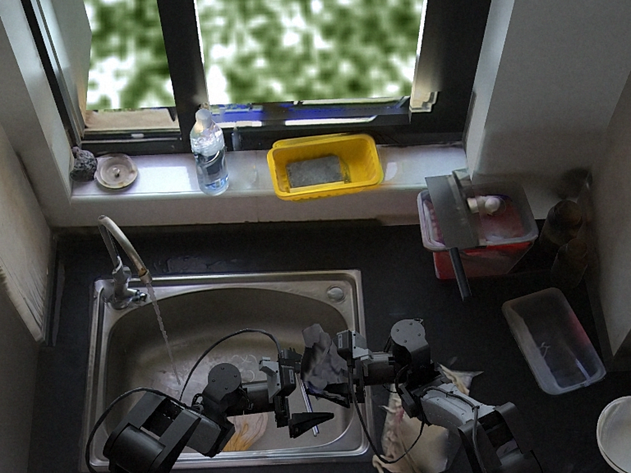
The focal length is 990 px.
Estimate the true distance between the tap spout at [146, 280] and the yellow plastic basket at [353, 146].
(1) 0.89 metres
(2) 0.31 metres
(3) 0.53 metres
(4) 0.18 metres
3
Which one is more in the foreground, the grey cloth at [324, 369] or the yellow plastic basket at [353, 146]?
(1) the yellow plastic basket
(2) the grey cloth
2
Length of the straight line joining the clear water bottle at [212, 160] and the clear plastic box at [567, 356]?
(1) 0.44 metres
(2) 0.80 metres
2
How far away from the viewer does the surface at [407, 383] sit?
(1) 1.67 metres
(2) 0.86 metres
1
the camera and the tap spout at [146, 280] more than 4 metres apart?
(1) No
(2) Yes
1
Please tell me the depth of the cleaver knife at [457, 224] as seen from the camera.
(1) 0.82 metres
(2) 1.26 metres
(3) 0.54 metres
(4) 1.92 metres
4
Estimate the distance that separates the surface at [407, 383] and the cleaver knife at [457, 224].
(1) 1.84 metres
(2) 0.38 metres
(3) 0.17 metres
(4) 0.84 metres
2
